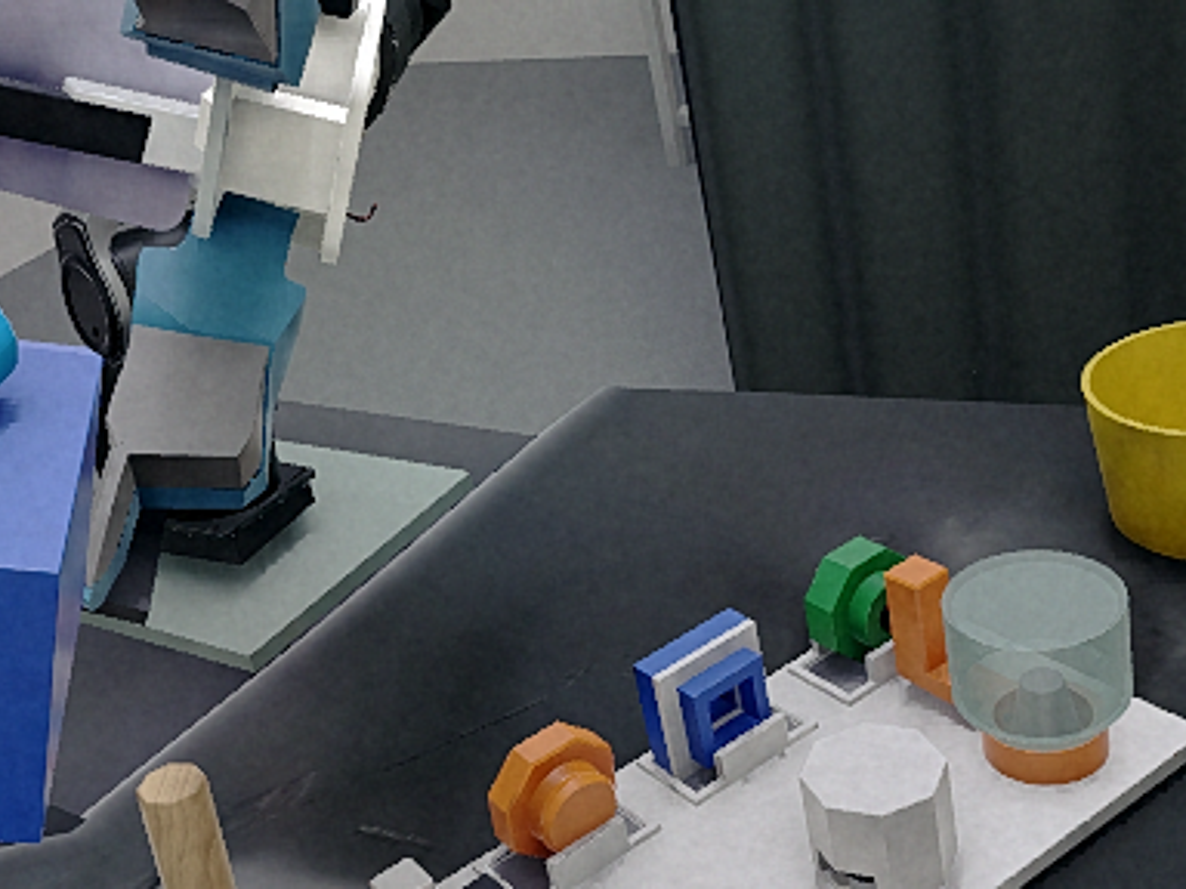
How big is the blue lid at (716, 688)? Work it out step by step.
True span ≈ 4.7 cm
Edges: (646, 731), (762, 661)
Apparent span = sqrt((762 - 646)^2 + (731 - 661)^2) = 135 px
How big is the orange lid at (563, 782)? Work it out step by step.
True span ≈ 4.6 cm
Edges: (494, 827), (611, 753)
Apparent span = sqrt((611 - 494)^2 + (827 - 753)^2) = 138 px
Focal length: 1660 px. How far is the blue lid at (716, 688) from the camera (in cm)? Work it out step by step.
Depth = focal length * true span / apparent span = 1660 * 4.7 / 135 = 57.8 cm
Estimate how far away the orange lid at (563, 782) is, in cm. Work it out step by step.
Depth = focal length * true span / apparent span = 1660 * 4.6 / 138 = 55.3 cm
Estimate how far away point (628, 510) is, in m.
0.77
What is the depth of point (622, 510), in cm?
77.2
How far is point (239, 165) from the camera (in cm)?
41.8
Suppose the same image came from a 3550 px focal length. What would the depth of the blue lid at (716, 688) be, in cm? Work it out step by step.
Depth = focal length * true span / apparent span = 3550 * 4.7 / 135 = 123.6 cm
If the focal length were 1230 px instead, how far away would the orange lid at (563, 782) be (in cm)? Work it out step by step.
Depth = focal length * true span / apparent span = 1230 * 4.6 / 138 = 41.0 cm
